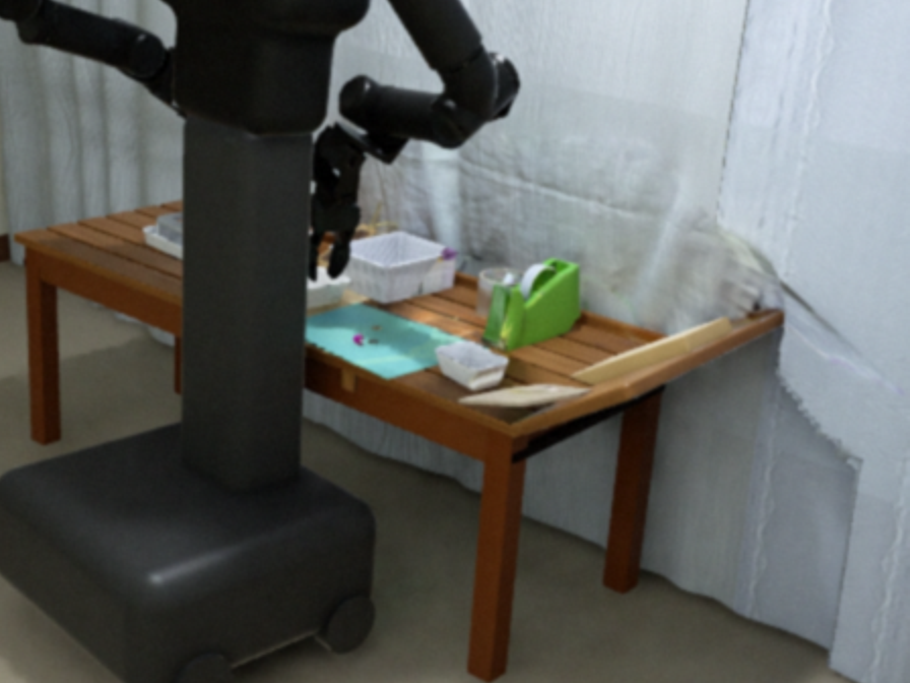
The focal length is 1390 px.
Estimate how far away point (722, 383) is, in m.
2.301
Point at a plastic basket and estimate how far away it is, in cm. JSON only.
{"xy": [395, 277], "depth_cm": 247.1}
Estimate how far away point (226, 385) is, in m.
2.132
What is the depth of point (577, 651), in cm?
226.7
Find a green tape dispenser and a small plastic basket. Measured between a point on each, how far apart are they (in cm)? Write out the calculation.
Green tape dispenser: pixel (527, 318), depth ≈ 230.9 cm
Small plastic basket: pixel (468, 373), depth ≈ 210.7 cm
Gap in the image plane ≈ 13.7 cm
Depth gap = 230.9 - 210.7 = 20.2 cm
Distance = √(gap in the image plane² + depth gap²) = √(13.7² + 20.2²) = 24.4 cm
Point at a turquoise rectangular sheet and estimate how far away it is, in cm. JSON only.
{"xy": [386, 356], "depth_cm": 222.8}
